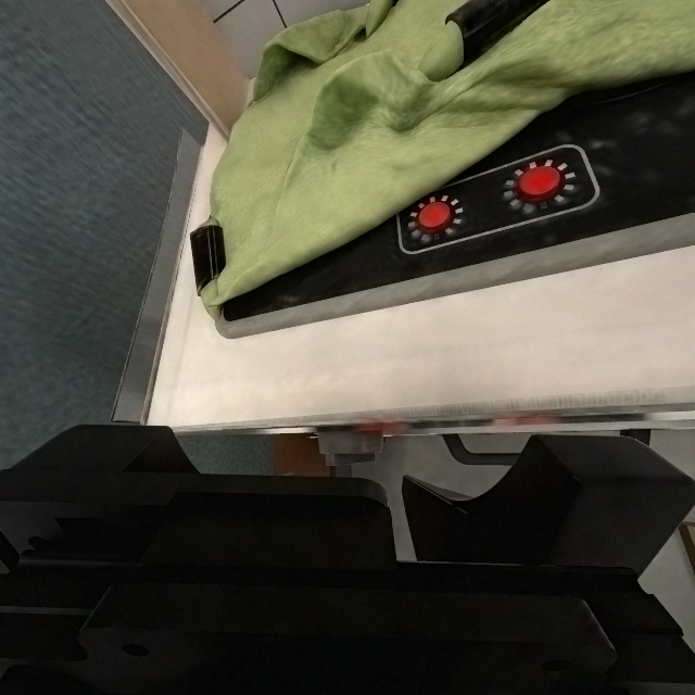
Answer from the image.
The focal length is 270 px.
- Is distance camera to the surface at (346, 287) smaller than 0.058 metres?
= No.
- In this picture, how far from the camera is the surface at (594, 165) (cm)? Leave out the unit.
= 9.5
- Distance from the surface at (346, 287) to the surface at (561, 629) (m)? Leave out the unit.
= 0.113
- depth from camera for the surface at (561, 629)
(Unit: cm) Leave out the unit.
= 2.5
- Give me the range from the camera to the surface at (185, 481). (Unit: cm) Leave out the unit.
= 3.8
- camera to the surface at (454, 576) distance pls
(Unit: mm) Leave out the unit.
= 35
